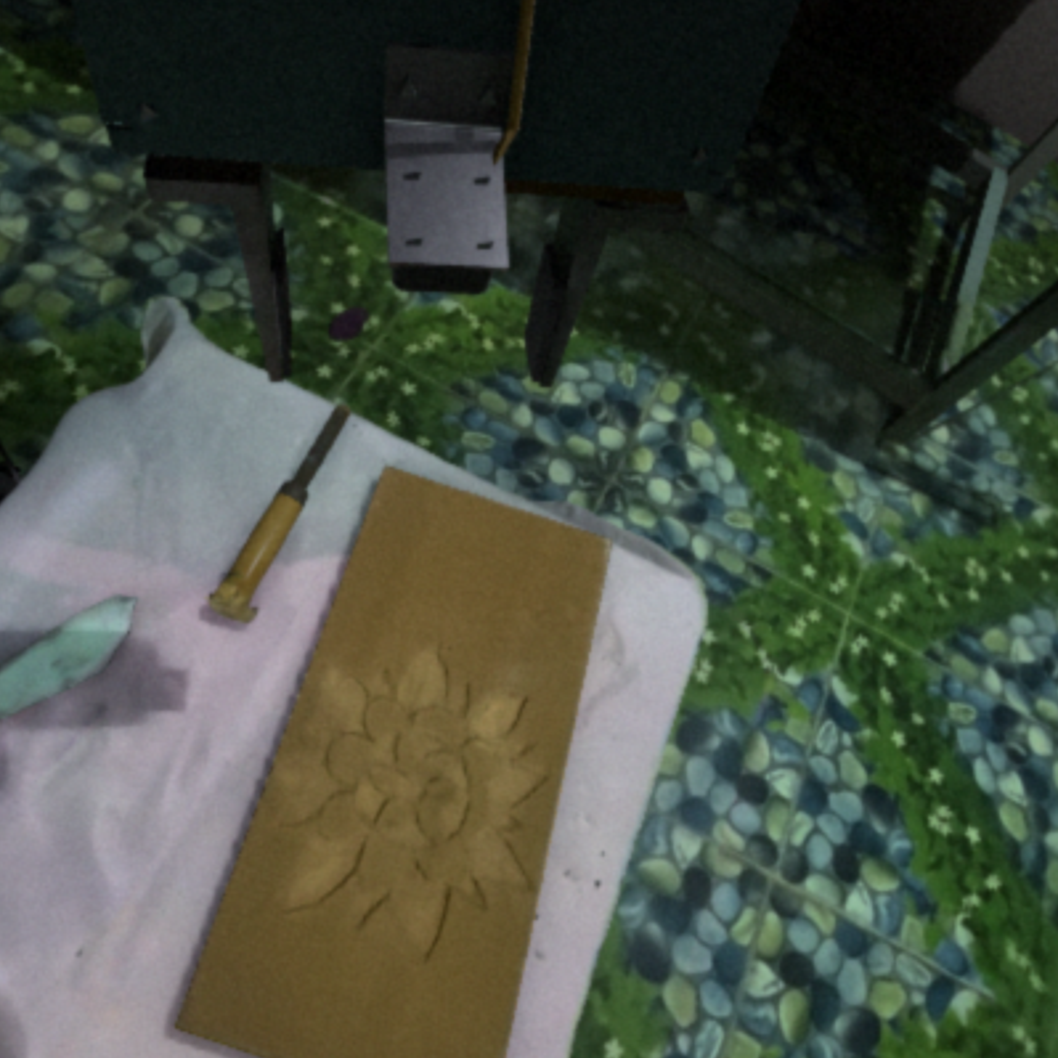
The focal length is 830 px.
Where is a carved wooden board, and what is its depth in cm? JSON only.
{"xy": [356, 884], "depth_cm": 47.4}
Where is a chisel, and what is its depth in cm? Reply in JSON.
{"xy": [245, 574], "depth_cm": 53.0}
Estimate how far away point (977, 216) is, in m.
1.546
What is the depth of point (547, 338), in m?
0.269
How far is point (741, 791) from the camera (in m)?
1.069
